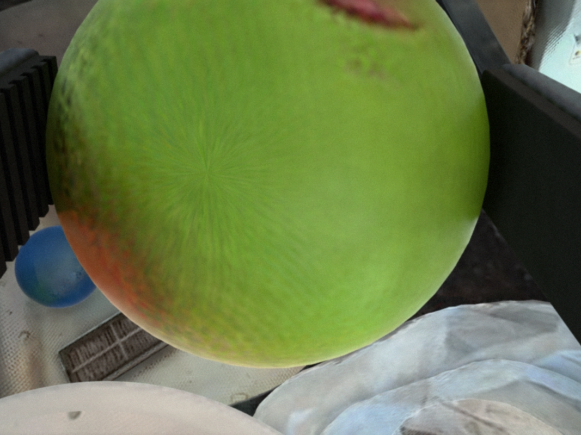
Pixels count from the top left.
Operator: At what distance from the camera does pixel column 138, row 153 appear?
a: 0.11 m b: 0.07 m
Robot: b
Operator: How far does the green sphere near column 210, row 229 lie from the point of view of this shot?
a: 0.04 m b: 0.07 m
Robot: b
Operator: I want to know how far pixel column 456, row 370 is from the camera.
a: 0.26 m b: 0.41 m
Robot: a
